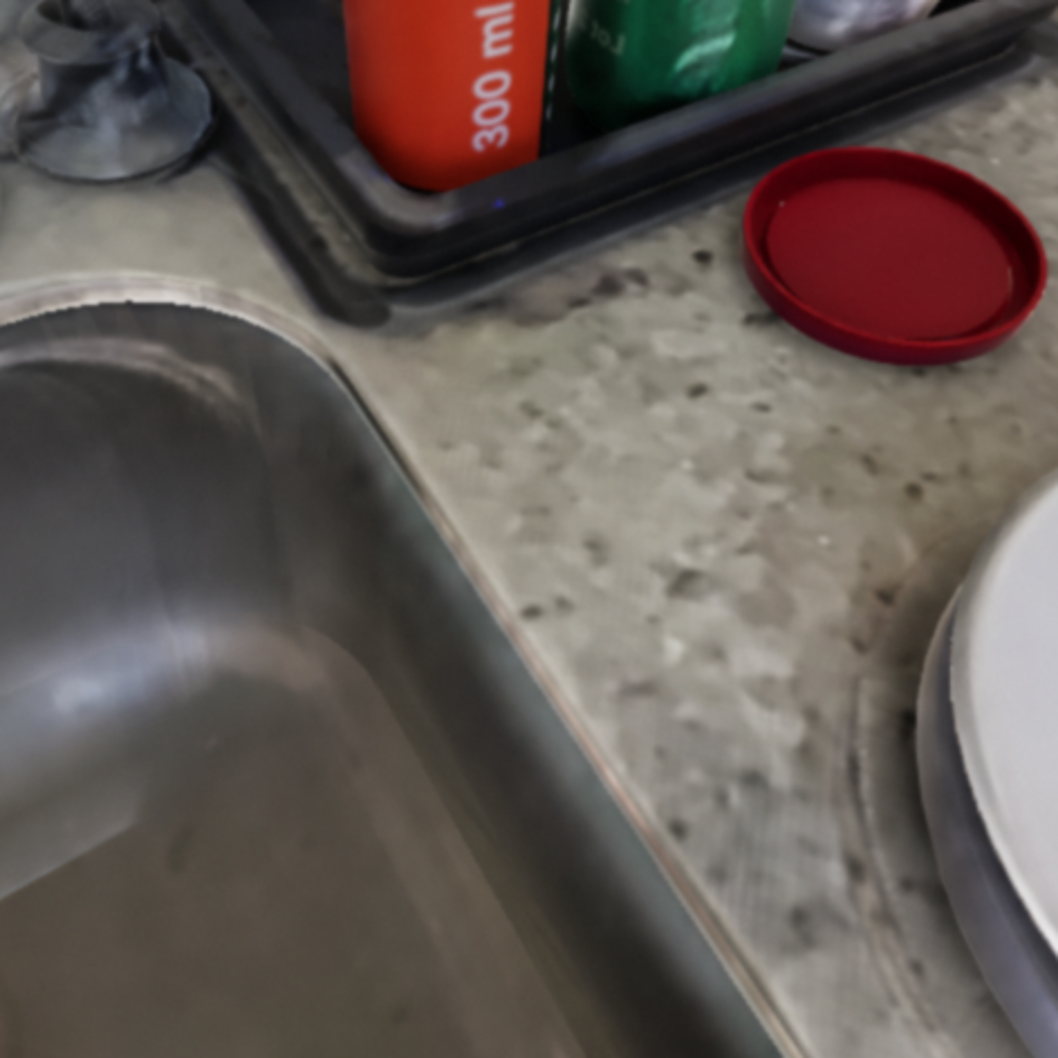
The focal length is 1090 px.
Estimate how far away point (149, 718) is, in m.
0.432
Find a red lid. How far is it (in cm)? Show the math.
Pixel: (843, 267)
Endpoints: (740, 256), (1046, 256)
Size in the image = 1046 − 740 = 306 px
Actual size ≈ 8.4 cm
Distance from the camera = focal length × actual size ÷ size in the image = 1090 × 8.4 ÷ 306 = 29.9 cm
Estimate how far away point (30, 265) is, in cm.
30.3
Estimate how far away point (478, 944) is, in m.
0.374
